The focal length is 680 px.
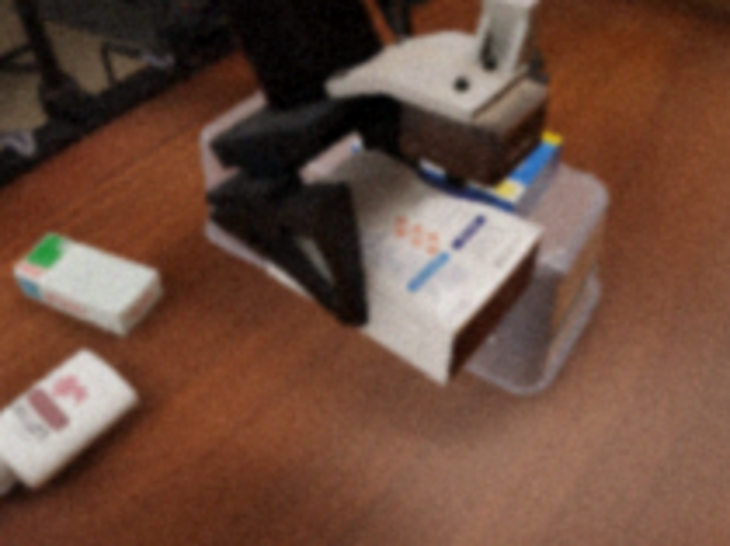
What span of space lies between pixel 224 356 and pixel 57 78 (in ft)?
1.379

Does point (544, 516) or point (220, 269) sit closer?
point (544, 516)

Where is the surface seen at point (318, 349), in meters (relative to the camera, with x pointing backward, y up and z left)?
(-0.475, -0.054, 0.033)

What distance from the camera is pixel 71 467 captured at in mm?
402

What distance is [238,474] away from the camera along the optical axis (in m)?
0.403

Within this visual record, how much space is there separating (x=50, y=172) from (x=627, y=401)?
58.0 cm

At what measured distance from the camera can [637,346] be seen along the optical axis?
466 millimetres

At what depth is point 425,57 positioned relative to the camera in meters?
0.241

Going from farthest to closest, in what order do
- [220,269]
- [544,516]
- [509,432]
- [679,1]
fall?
[679,1]
[220,269]
[509,432]
[544,516]

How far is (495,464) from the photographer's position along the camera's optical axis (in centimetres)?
40.5

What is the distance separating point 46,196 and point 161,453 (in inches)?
13.24

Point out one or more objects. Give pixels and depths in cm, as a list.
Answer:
- white small bottle (64, 394): 40.7 cm
- white box (471, 269): 29.0 cm

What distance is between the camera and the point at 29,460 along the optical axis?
374 millimetres

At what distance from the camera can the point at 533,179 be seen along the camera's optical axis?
15.52 inches

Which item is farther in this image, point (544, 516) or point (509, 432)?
point (509, 432)

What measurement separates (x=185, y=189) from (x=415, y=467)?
0.349 metres

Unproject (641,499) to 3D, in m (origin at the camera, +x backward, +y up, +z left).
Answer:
(-0.381, -0.138, -0.172)

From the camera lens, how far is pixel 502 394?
0.442 metres
